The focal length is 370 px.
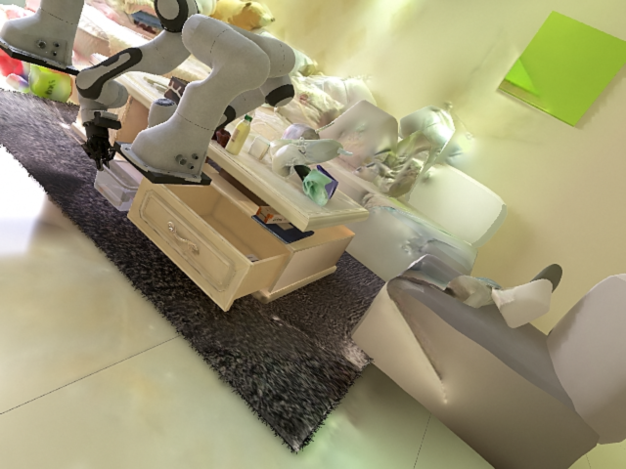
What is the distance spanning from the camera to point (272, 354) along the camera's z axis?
4.198 feet

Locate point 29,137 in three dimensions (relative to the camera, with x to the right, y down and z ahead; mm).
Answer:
(-1253, -431, 1652)

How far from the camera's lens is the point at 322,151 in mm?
1638

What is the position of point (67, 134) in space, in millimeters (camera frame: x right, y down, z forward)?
(-1223, -501, 1865)

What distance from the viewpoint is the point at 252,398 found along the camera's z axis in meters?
1.079

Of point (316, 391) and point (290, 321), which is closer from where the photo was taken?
point (316, 391)

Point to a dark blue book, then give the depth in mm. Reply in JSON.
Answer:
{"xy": [288, 232], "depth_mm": 1463}

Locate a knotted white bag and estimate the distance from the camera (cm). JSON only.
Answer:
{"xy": [288, 160], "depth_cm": 155.9}

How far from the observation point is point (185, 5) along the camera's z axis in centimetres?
117.6

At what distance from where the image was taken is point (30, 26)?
1167 mm

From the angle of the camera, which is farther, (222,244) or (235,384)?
(222,244)

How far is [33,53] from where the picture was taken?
3.925 feet

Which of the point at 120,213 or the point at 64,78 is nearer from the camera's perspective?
the point at 120,213

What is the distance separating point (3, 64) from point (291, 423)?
2.381m

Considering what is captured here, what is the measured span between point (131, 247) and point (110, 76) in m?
0.593

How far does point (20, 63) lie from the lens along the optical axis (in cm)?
201.8

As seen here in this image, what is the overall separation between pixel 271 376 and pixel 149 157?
2.448 ft

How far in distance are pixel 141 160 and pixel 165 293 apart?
1.685ft

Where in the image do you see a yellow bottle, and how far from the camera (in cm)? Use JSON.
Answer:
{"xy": [242, 129], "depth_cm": 144.1}

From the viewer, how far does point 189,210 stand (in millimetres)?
1247
